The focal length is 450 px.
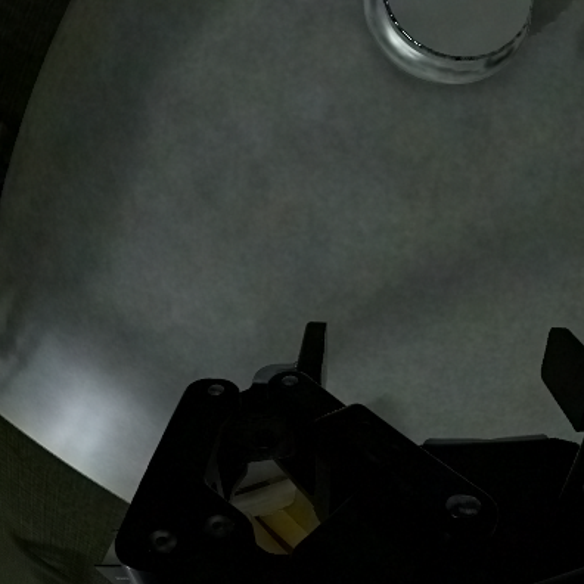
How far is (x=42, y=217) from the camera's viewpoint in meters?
0.291

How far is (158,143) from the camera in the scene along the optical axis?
0.255 meters

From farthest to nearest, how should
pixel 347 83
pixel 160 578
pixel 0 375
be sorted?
pixel 0 375 > pixel 347 83 > pixel 160 578

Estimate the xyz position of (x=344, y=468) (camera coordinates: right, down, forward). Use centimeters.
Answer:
(1.1, 3.8, 9.3)

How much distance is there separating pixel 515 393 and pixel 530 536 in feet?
0.801

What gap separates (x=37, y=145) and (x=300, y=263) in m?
0.202

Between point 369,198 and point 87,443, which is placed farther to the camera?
point 87,443

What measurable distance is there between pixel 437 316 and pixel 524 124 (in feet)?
0.414

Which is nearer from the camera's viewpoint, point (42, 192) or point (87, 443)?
point (42, 192)

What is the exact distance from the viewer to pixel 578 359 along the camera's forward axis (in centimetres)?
11.9

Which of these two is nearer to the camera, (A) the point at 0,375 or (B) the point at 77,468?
(A) the point at 0,375

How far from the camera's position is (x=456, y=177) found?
0.759 feet

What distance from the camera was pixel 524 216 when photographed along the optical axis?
0.231 metres

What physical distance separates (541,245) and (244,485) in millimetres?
293

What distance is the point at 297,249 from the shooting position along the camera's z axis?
0.265 meters

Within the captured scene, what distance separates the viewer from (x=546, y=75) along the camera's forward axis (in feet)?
0.650

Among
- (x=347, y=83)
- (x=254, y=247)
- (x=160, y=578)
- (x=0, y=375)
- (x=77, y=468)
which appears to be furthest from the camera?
(x=77, y=468)

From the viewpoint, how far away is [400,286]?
0.861 feet

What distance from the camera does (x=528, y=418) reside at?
283mm

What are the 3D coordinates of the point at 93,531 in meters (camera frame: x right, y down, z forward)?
(-0.665, 0.760, 1.227)

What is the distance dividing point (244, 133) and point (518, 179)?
0.158 meters

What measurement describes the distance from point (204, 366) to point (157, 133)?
0.158m

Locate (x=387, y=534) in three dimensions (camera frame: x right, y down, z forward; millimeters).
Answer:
(15, 41, 68)
